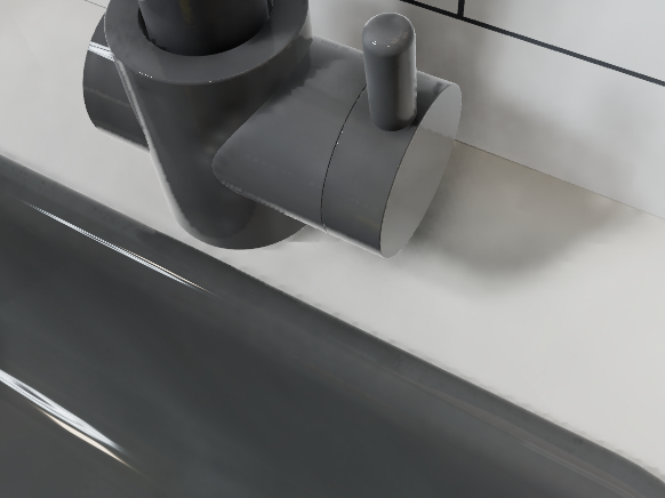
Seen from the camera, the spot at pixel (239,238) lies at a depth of 6.1 inches.
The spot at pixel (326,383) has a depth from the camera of 5.7 inches.
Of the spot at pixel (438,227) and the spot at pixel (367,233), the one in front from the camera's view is the spot at pixel (367,233).
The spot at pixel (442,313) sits 5.9 inches from the camera.
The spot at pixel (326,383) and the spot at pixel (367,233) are 1.3 inches apart.
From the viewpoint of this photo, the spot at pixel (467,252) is 6.2 inches away.
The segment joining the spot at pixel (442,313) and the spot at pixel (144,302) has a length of 2.4 inches.
